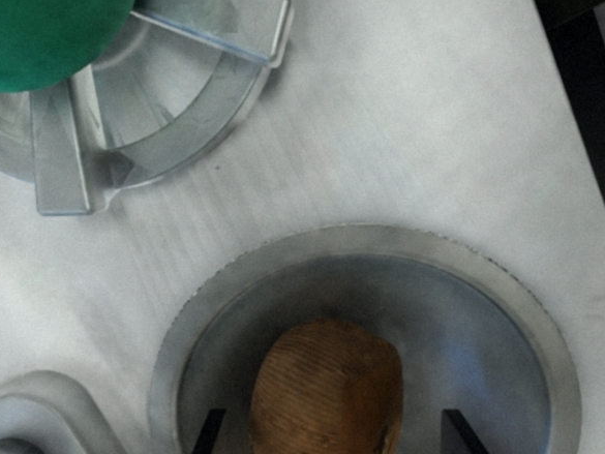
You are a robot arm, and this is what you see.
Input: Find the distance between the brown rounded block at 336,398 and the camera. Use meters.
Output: Approx. 0.149 meters.
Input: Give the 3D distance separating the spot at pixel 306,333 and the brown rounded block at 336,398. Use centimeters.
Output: Approx. 3.4 centimeters.
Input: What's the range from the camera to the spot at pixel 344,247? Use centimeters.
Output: Approx. 14.5 centimeters.
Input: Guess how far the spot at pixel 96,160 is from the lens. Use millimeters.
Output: Approx. 129 millimeters.
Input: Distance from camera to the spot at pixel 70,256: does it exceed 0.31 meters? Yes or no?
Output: No.
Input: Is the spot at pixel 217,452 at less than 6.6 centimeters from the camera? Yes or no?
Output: No.
